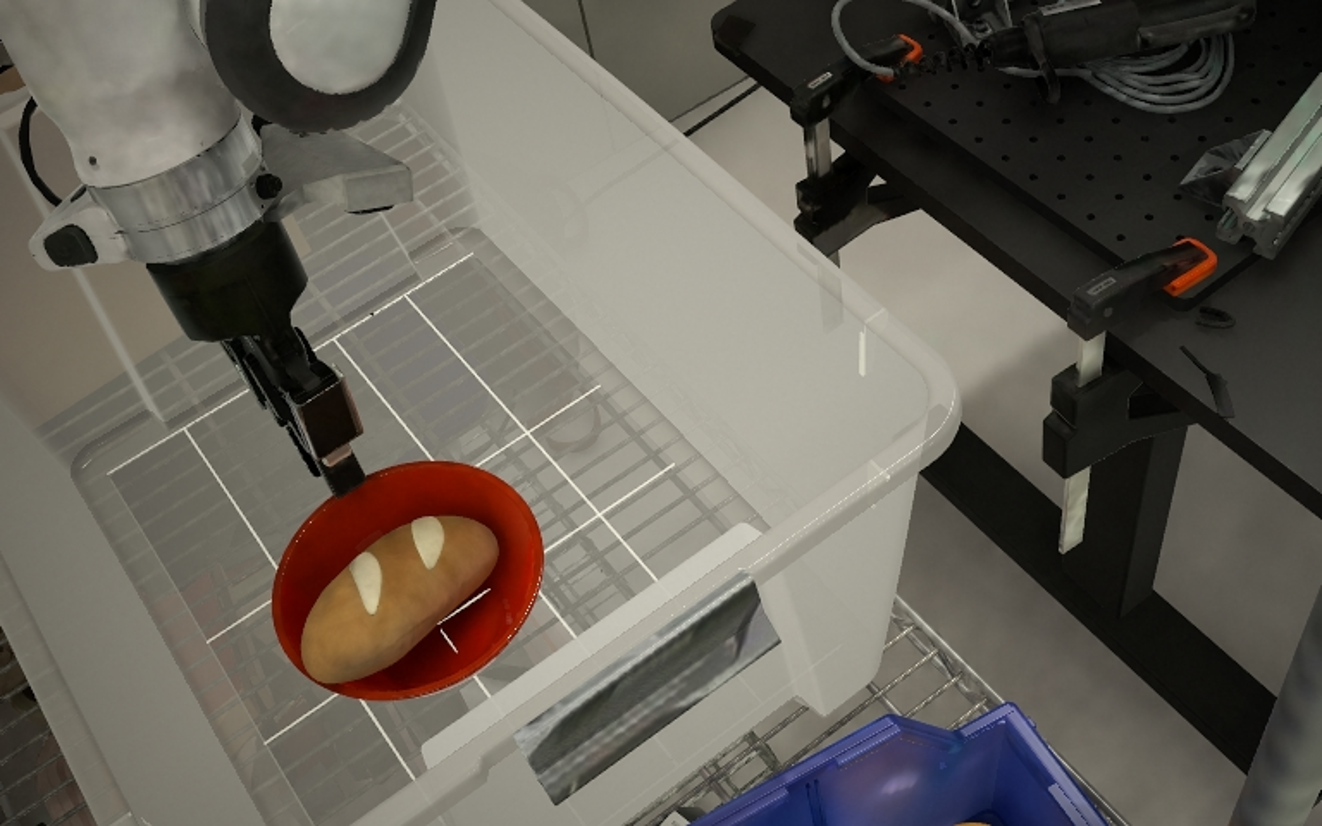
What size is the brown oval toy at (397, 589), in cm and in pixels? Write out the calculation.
True size ~ 13.4 cm
Opposite edges: (308, 672), (474, 519)
Apparent size = sqrt((474 - 308)**2 + (672 - 519)**2) = 226 px
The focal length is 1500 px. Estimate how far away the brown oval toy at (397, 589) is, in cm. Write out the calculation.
Distance = focal length * true size / apparent size = 1500 * 13.4 / 226 = 88.9 cm
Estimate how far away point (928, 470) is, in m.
1.691
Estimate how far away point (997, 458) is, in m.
1.685
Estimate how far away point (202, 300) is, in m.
0.792
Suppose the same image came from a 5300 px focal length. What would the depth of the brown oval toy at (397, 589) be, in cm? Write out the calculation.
Distance = focal length * true size / apparent size = 5300 * 13.4 / 226 = 314.2 cm
